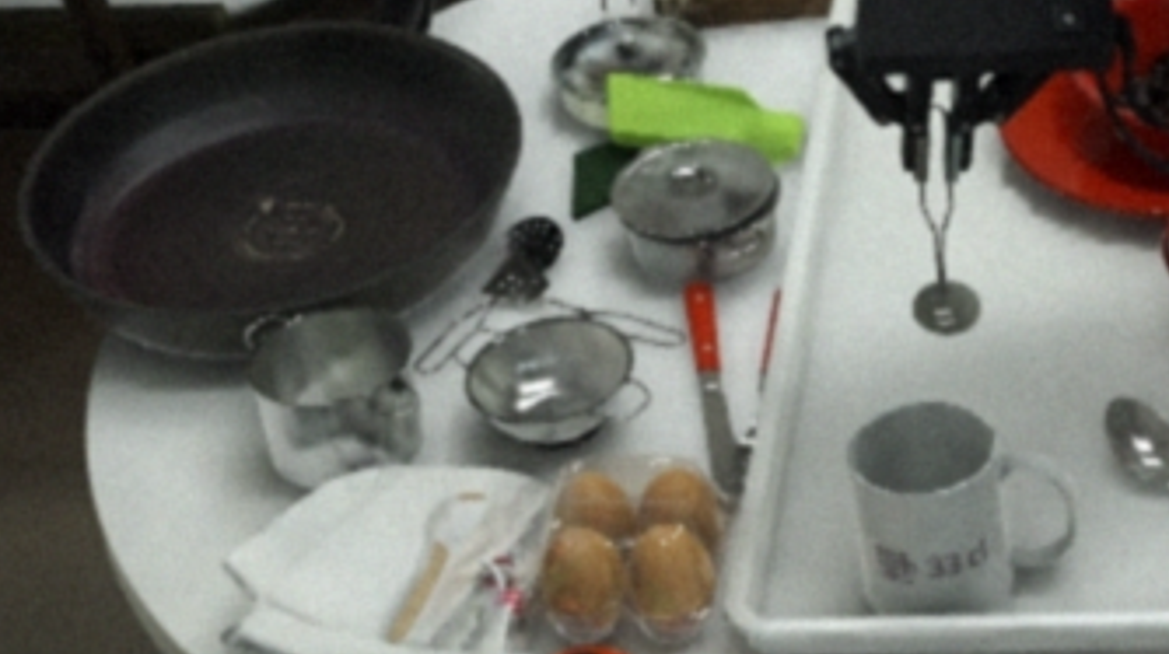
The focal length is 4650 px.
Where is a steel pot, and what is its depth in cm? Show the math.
Location: (313, 389)
Edges: (259, 407), (415, 383)
Size in pixels = √((415 − 259)² + (407 − 383)²) = 158 px
Real size ≈ 9.0 cm
Depth = focal length × real size / size in pixels = 4650 × 9.0 / 158 = 264.9 cm
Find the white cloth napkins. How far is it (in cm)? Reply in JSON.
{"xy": [386, 522], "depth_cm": 260.1}
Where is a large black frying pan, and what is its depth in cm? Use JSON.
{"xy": [278, 138], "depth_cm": 296.9}
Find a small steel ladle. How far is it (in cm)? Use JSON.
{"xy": [950, 295], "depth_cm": 252.6}
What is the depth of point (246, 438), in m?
2.722
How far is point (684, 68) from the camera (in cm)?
294.0
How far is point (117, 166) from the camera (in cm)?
294.3
